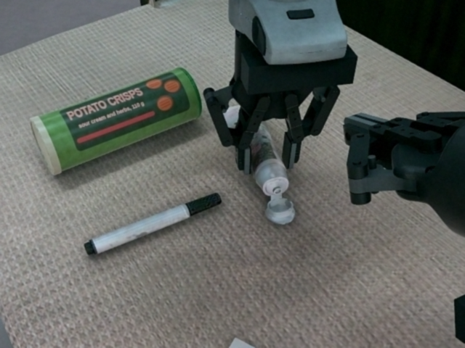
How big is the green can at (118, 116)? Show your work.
True size ≈ 17.4 cm
Edges: (52, 143), (196, 87)
Size in pixels = √((196 - 52)² + (143 - 87)²) = 155 px
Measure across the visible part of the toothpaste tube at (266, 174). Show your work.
True size ≈ 3.4 cm
Edges: (254, 178), (285, 169)
Size in pixels = √((285 - 254)² + (178 - 169)²) = 32 px
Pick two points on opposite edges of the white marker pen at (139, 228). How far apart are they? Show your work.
True size ≈ 10.8 cm
Edges: (85, 250), (188, 210)
Size in pixels = √((188 - 85)² + (250 - 210)²) = 110 px
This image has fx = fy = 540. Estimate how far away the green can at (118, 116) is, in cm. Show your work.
Distance from the camera = focal length · true size / size in pixels = 540 · 17.4 / 155 = 60.6 cm
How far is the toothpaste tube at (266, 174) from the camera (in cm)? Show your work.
Distance from the camera = focal length · true size / size in pixels = 540 · 3.4 / 32 = 57.4 cm
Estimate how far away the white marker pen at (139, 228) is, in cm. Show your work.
Distance from the camera = focal length · true size / size in pixels = 540 · 10.8 / 110 = 53.0 cm
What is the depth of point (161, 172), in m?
0.608
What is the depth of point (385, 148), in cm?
36.5
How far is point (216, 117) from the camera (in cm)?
52.0
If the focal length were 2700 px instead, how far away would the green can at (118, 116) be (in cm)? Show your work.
Distance from the camera = focal length · true size / size in pixels = 2700 · 17.4 / 155 = 303.1 cm
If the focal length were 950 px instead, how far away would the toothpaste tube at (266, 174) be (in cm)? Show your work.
Distance from the camera = focal length · true size / size in pixels = 950 · 3.4 / 32 = 100.9 cm
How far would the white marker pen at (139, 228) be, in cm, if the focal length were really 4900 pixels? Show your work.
Distance from the camera = focal length · true size / size in pixels = 4900 · 10.8 / 110 = 481.1 cm
